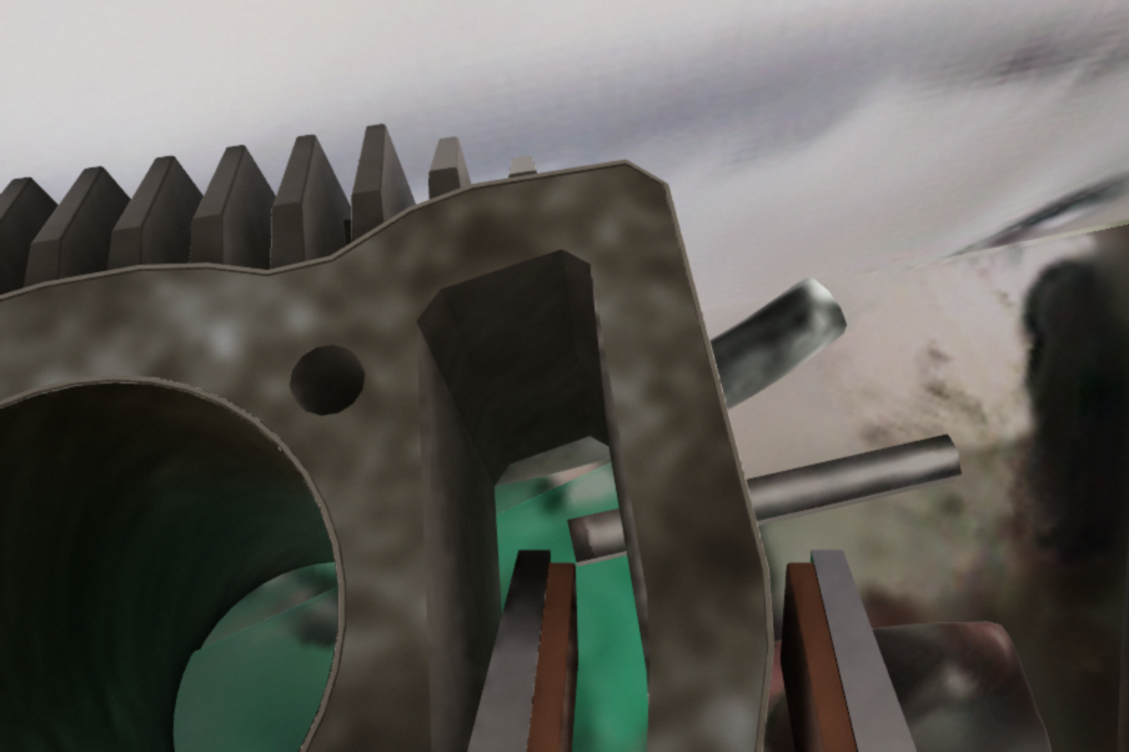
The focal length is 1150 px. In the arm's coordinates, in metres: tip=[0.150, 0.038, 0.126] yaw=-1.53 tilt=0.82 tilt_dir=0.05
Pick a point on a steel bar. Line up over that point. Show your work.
Steel bar: pixel (913, 470)
Going straight down, the gripper lands at: (670, 662)
Gap right in the picture ≈ 0.047 m
Gap up in the picture ≈ 0.038 m
Picture right, in the arm's axes = (cos(yaw), sin(yaw)) = (cos(-1.53), sin(-1.53)) = (0.041, -0.999)
Picture up, in the arm's axes = (-sin(yaw), cos(yaw)) = (0.999, 0.041)
Move = gap right × picture right + gap up × picture up = 0.047 × (0.041, -0.999) + 0.038 × (0.999, 0.041) = (0.040, -0.045) m
Goal = tip + move = (0.150, 0.038) + (0.040, -0.045) = (0.190, -0.007) m
Length of the move = √(0.040² + (-0.045)²) = 0.060 m
Lined up to begin with (within 0.02 m)? 0.060 ≥ 0.02, so no
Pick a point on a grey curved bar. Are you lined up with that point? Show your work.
Grey curved bar: pixel (761, 355)
Going straight down, the gripper lands at: (670, 662)
Gap right in the picture ≈ 0.018 m
Gap up in the picture ≈ 0.060 m
Picture right, in the arm's axes = (cos(yaw), sin(yaw)) = (cos(-1.53), sin(-1.53)) = (0.041, -0.999)
Picture up, in the arm's axes = (-sin(yaw), cos(yaw)) = (0.999, 0.041)
Move = gap right × picture right + gap up × picture up = 0.018 × (0.041, -0.999) + 0.060 × (0.999, 0.041) = (0.061, -0.016) m
Goal = tip + move = (0.150, 0.038) + (0.061, -0.016) = (0.211, 0.022) m
Length of the move = √(0.061² + (-0.016)²) = 0.063 m
Lined up (within 0.02 m)? 0.063 ≥ 0.02, so no
